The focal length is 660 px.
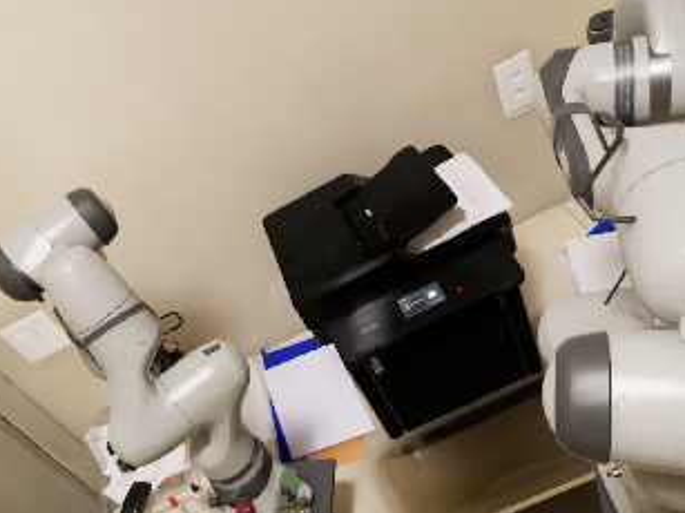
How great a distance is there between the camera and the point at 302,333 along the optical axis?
183.0 centimetres

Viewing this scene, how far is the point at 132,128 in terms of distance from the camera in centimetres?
137.3

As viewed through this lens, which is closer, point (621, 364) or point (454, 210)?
point (621, 364)

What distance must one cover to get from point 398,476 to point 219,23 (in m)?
1.008

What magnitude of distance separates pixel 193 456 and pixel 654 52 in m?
0.868

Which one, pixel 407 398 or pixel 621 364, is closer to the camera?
pixel 621 364

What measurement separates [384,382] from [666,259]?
0.908 m

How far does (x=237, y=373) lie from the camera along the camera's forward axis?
1.011 meters

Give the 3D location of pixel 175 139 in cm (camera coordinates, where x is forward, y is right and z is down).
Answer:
(141.5, -36.9, -25.2)

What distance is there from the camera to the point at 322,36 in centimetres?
138.7

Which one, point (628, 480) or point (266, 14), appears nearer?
point (628, 480)

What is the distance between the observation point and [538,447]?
1356mm

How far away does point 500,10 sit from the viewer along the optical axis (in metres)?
1.471

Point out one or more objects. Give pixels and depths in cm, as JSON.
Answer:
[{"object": "papers", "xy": [152, 471], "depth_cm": 159.6}, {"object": "black printer", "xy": [480, 340], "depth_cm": 135.4}]

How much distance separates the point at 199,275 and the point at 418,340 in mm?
593

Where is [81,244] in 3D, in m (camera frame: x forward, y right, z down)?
(0.984, -0.408, -0.018)

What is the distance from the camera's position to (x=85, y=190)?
1002mm

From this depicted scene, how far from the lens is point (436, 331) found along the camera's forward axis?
4.501 ft
